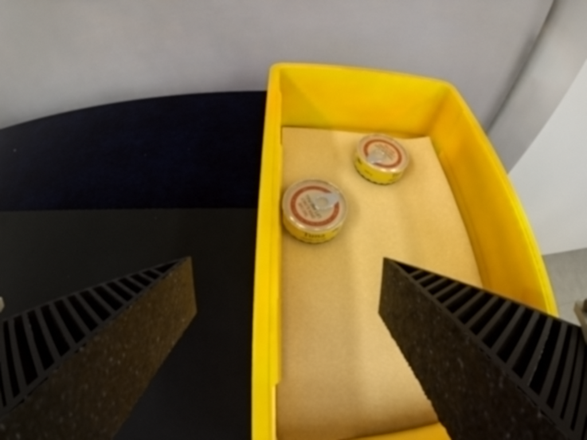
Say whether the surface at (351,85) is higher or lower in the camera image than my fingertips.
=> higher
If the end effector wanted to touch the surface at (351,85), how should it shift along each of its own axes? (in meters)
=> 0.085 metres right; 0.179 metres up; 0.271 metres forward
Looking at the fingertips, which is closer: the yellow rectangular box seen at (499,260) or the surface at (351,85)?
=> the yellow rectangular box seen at (499,260)
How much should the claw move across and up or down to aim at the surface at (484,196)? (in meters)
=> 0.235 metres right; 0.031 metres up
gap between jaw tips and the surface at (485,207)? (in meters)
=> approximately 0.289 metres
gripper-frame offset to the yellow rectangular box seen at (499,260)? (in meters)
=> 0.236 metres right; 0.039 metres down; 0.129 metres forward
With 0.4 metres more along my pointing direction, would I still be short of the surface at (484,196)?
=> no
